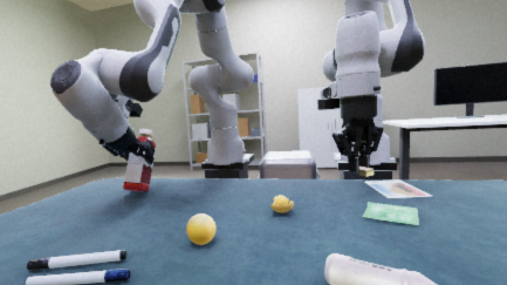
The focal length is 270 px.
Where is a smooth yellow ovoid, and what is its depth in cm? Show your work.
Pixel: (203, 229)
Edges: (190, 218), (211, 239)
Apparent size = sqrt((211 - 190)^2 + (239 - 218)^2) = 30 px
Real size ≈ 4.9 cm
Distance = focal length * real size / apparent size = 270 * 4.9 / 30 = 44.1 cm
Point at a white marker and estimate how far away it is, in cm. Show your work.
Pixel: (80, 276)
Edges: (24, 282), (103, 276)
Apparent size = sqrt((103 - 24)^2 + (282 - 276)^2) = 79 px
Real size ≈ 10.6 cm
Distance = focal length * real size / apparent size = 270 * 10.6 / 79 = 36.2 cm
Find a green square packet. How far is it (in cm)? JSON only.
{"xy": [411, 218], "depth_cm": 49.0}
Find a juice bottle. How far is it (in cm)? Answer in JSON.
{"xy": [139, 174], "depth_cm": 75.0}
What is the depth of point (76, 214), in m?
0.649
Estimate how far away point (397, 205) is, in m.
0.563
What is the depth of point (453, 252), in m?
0.381
